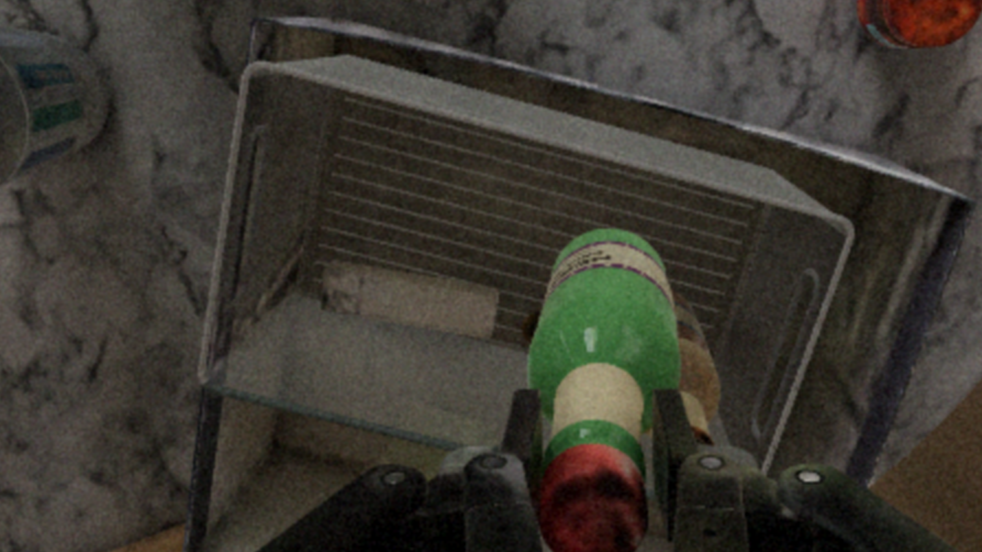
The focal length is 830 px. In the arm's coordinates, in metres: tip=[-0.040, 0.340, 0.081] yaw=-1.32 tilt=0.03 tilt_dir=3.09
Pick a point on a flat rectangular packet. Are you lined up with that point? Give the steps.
Flat rectangular packet: at (433, 308)
Where the gripper would land: (592, 261)
Error right in the image ≈ -0.087 m
Error up in the image ≈ -0.058 m
Image right, in the arm's axes = (cos(yaw), sin(yaw)) = (cos(-1.32), sin(-1.32)) = (0.248, -0.969)
Image up, in the arm's axes = (-sin(yaw), cos(yaw)) = (0.969, 0.248)
Move = error right × image right + error up × image up = -0.087 × (0.248, -0.969) + (-0.058) × (0.969, 0.248) = (-0.078, 0.070) m
Target = tip + move = (-0.040, 0.340) + (-0.078, 0.070) = (-0.118, 0.410) m
Length of the move = √((-0.078)² + 0.070²) = 0.105 m
Lined up (within 0.02 m)? 0.105 ≥ 0.02, so no
